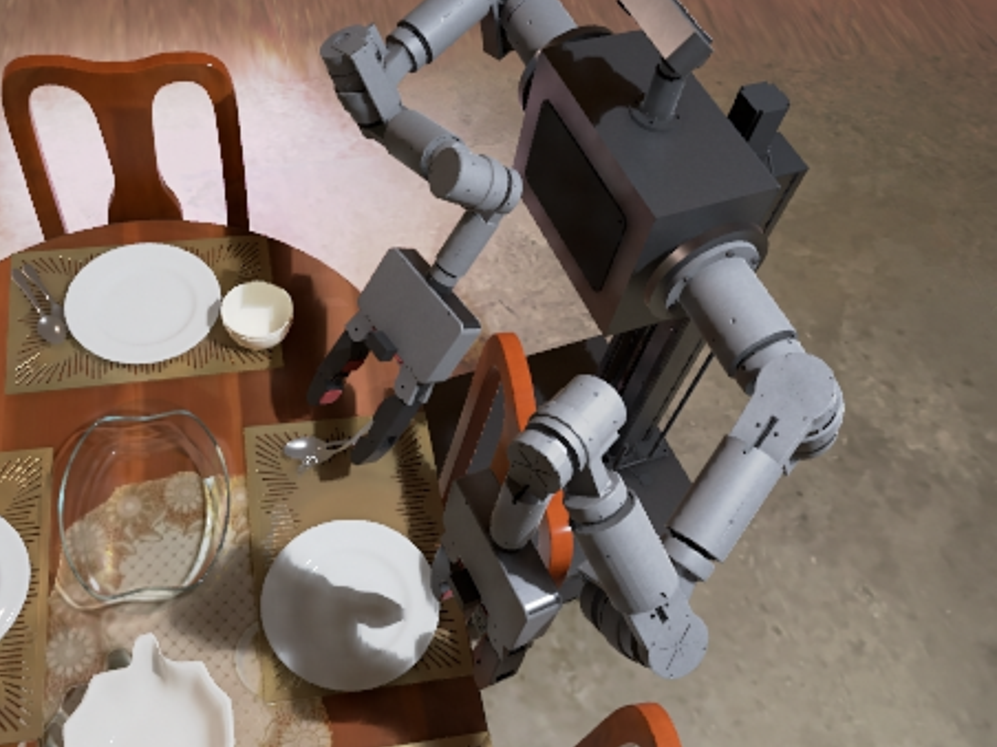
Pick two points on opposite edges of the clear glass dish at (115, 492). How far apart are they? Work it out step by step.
Real span ≈ 24.5 cm
Edges: (57, 506), (228, 506)
Span in pixels = 228 − 57 = 171 px
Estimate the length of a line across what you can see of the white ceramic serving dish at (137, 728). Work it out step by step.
Real span ≈ 21.4 cm
Edges: (64, 728), (233, 728)
Span in pixels = 233 − 64 = 169 px
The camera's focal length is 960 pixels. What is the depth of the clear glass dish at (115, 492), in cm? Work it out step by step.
Depth = focal length × real span / span in pixels = 960 × 24.5 / 171 = 137.5 cm
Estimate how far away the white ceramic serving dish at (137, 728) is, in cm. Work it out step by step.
Depth = focal length × real span / span in pixels = 960 × 21.4 / 169 = 121.6 cm
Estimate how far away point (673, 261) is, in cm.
115.5
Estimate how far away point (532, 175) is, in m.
1.388
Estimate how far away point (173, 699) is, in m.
1.313
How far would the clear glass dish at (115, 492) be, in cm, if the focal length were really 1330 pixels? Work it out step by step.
Depth = focal length × real span / span in pixels = 1330 × 24.5 / 171 = 190.6 cm
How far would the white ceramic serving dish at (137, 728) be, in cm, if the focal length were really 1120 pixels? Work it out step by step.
Depth = focal length × real span / span in pixels = 1120 × 21.4 / 169 = 141.8 cm
